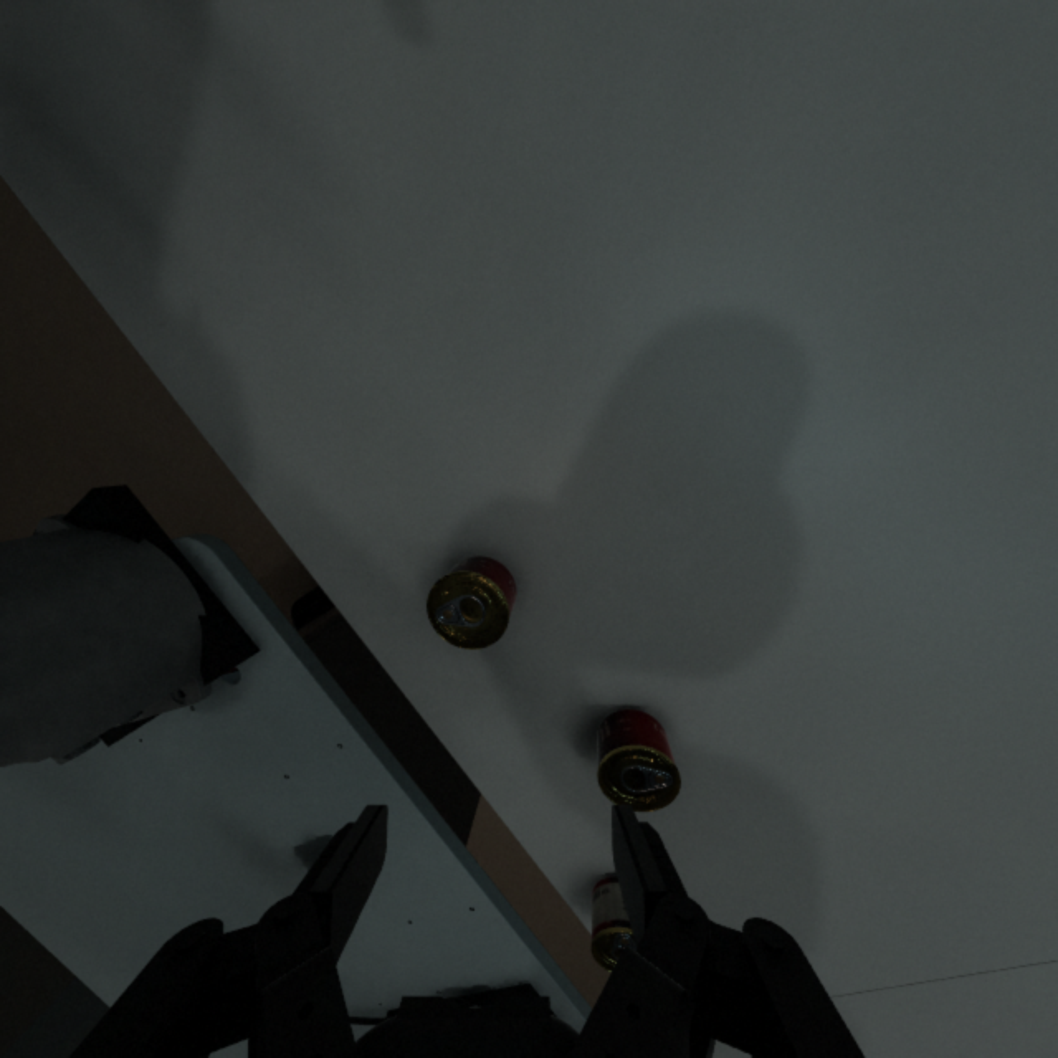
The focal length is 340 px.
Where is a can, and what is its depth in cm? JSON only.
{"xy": [637, 743], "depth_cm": 22.4}
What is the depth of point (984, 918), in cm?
25.7
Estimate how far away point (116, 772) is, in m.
0.376
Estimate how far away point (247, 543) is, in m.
1.185
